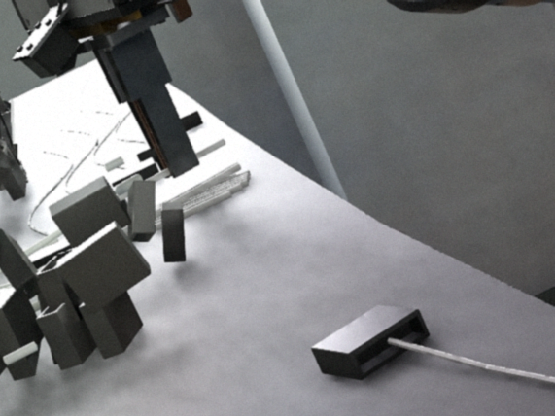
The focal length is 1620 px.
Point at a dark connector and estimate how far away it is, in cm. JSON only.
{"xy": [362, 338], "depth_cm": 51.3}
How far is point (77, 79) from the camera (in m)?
1.733
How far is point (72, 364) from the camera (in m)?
0.660
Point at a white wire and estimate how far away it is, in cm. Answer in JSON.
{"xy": [551, 379], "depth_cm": 43.9}
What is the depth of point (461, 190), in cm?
235.3
